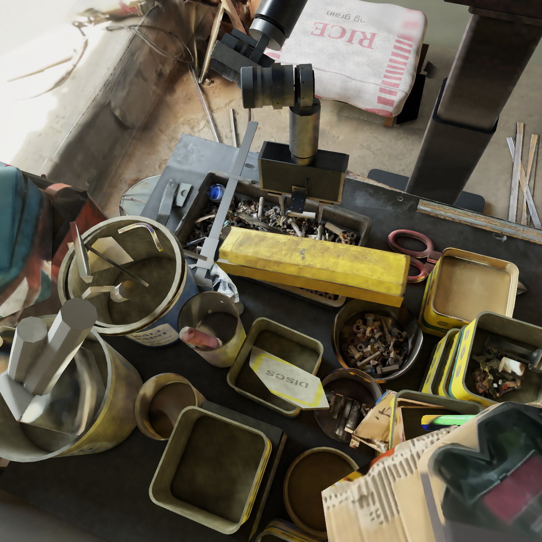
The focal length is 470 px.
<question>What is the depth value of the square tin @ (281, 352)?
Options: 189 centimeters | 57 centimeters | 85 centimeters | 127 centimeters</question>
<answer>85 centimeters</answer>
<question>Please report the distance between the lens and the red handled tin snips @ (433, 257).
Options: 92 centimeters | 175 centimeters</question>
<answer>92 centimeters</answer>
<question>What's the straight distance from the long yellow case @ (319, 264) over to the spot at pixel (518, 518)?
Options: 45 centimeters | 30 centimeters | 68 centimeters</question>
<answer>45 centimeters</answer>
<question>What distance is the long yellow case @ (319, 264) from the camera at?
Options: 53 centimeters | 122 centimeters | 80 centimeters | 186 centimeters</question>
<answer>80 centimeters</answer>
